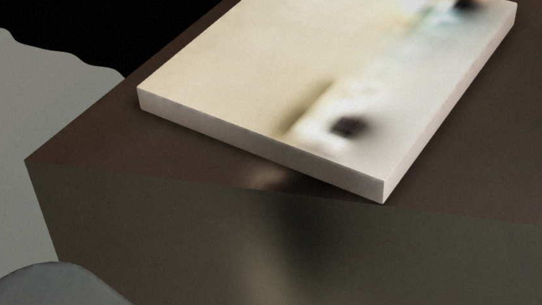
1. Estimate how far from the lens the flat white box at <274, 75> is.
31.1 centimetres
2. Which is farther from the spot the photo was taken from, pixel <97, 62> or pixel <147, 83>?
Pixel <97, 62>
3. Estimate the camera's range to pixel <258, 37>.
33.2 centimetres
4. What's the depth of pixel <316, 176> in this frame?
28.1 centimetres
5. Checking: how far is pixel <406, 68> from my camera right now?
31.0 centimetres
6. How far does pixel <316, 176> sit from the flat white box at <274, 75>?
5.1 centimetres
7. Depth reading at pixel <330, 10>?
34.5 centimetres
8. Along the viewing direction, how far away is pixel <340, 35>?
33.0 centimetres
